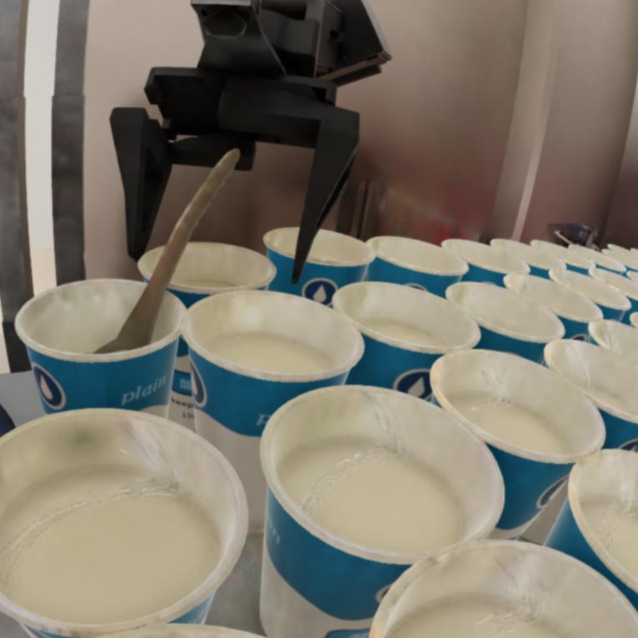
Depth check: which is nearer the camera, pixel (364, 395) or pixel (232, 630)?
A) pixel (364, 395) B) pixel (232, 630)
-> B
Depth check: which is nearer the camera, pixel (359, 186) or pixel (535, 515)?
A) pixel (359, 186) B) pixel (535, 515)
-> B
Depth check: which is nearer the camera, pixel (565, 322) or pixel (359, 610)?
A) pixel (359, 610) B) pixel (565, 322)
-> A
How far would I have to move to get from pixel (364, 395) to pixel (232, 630) in a straight line?
A) 0.09 metres B) 0.18 metres C) 0.36 metres D) 0.70 metres
-> A
